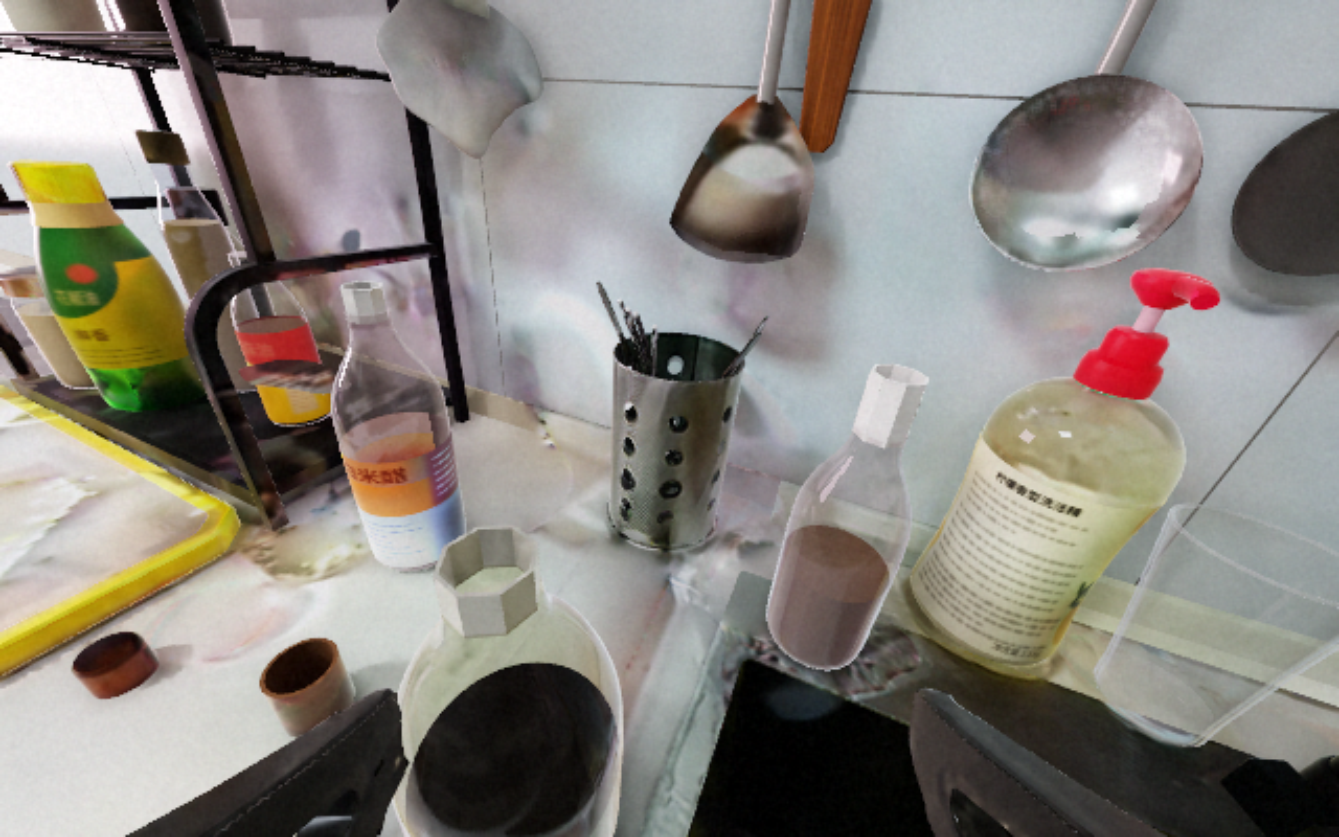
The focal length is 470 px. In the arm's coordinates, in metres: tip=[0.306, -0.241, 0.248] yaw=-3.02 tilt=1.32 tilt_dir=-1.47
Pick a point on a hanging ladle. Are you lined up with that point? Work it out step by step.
Hanging ladle: at (1101, 139)
Going straight down, the gripper lands: below the image
Error right in the image ≈ 0.238 m
Error up in the image ≈ 0.262 m
Image right, in the arm's axes = (cos(yaw), sin(yaw)) = (cos(-3.02), sin(-3.02)) = (-0.993, -0.121)
Image up, in the arm's axes = (-sin(yaw), cos(yaw)) = (0.121, -0.993)
Move = error right * image right + error up * image up = 0.238 * (-0.993, -0.121) + 0.262 * (0.121, -0.993) = (-0.205, -0.289) m
Goal = tip + move = (0.306, -0.241) + (-0.205, -0.289) = (0.101, -0.530) m
Length of the move = sqrt((-0.205)^2 + (-0.289)^2) = 0.354 m
Lined up (within 0.02 m)? 0.354 >= 0.02, so no
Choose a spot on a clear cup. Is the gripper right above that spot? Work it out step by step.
Clear cup: at (1206, 662)
Going straight down, the gripper lands: below the image
Error right in the image ≈ 0.308 m
Error up in the image ≈ 0.113 m
Image right, in the arm's axes = (cos(yaw), sin(yaw)) = (cos(-3.02), sin(-3.02)) = (-0.993, -0.121)
Image up, in the arm's axes = (-sin(yaw), cos(yaw)) = (0.121, -0.993)
Move = error right * image right + error up * image up = 0.308 * (-0.993, -0.121) + 0.113 * (0.121, -0.993) = (-0.292, -0.149) m
Goal = tip + move = (0.306, -0.241) + (-0.292, -0.149) = (0.014, -0.390) m
Length of the move = sqrt((-0.292)^2 + (-0.149)^2) = 0.328 m
Lined up (within 0.02 m)? 0.328 >= 0.02, so no
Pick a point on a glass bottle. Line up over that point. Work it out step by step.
Glass bottle: at (842, 513)
Going straight down, the gripper lands: below the image
Error right in the image ≈ 0.102 m
Error up in the image ≈ 0.151 m
Image right, in the arm's axes = (cos(yaw), sin(yaw)) = (cos(-3.02), sin(-3.02)) = (-0.993, -0.121)
Image up, in the arm's axes = (-sin(yaw), cos(yaw)) = (0.121, -0.993)
Move = error right * image right + error up * image up = 0.102 * (-0.993, -0.121) + 0.151 * (0.121, -0.993) = (-0.083, -0.162) m
Goal = tip + move = (0.306, -0.241) + (-0.083, -0.162) = (0.223, -0.403) m
Length of the move = sqrt((-0.083)^2 + (-0.162)^2) = 0.182 m
Lined up to begin with (within 0.02 m)? 0.182 >= 0.02, so no
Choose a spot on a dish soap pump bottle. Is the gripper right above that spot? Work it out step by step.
Dish soap pump bottle: at (992, 543)
Going straight down, the gripper lands: below the image
Error right in the image ≈ 0.217 m
Error up in the image ≈ 0.176 m
Image right, in the arm's axes = (cos(yaw), sin(yaw)) = (cos(-3.02), sin(-3.02)) = (-0.993, -0.121)
Image up, in the arm's axes = (-sin(yaw), cos(yaw)) = (0.121, -0.993)
Move = error right * image right + error up * image up = 0.217 * (-0.993, -0.121) + 0.176 * (0.121, -0.993) = (-0.194, -0.201) m
Goal = tip + move = (0.306, -0.241) + (-0.194, -0.201) = (0.112, -0.442) m
Length of the move = sqrt((-0.194)^2 + (-0.201)^2) = 0.279 m
Lined up (within 0.02 m)? 0.279 >= 0.02, so no
